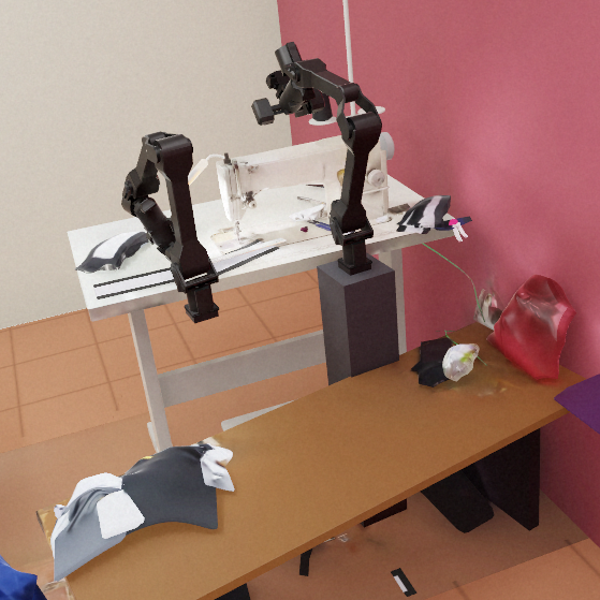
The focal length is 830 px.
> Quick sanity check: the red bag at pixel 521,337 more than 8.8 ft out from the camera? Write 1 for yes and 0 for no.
0
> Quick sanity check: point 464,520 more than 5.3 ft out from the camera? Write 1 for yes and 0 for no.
1
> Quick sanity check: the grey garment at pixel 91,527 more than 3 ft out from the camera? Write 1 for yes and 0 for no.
1
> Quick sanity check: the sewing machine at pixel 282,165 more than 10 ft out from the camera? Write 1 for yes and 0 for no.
0
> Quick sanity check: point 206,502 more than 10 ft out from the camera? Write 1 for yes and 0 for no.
0
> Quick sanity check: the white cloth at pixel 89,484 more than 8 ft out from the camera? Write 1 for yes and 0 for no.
0
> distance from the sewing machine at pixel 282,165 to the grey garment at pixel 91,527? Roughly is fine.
Roughly 3 ft in a straight line.
